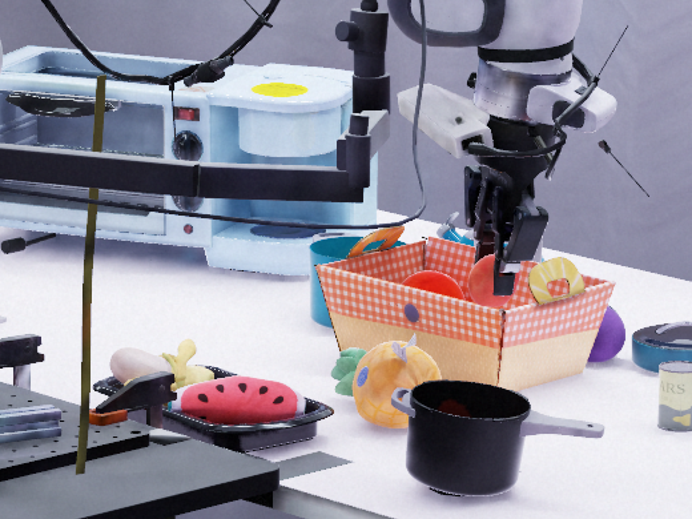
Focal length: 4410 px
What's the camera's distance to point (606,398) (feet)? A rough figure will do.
15 feet
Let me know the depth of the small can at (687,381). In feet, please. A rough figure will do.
14 feet
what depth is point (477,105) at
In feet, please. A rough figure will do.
14 feet
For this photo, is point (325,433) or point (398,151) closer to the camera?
Point (325,433)
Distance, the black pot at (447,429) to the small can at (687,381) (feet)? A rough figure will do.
1 foot
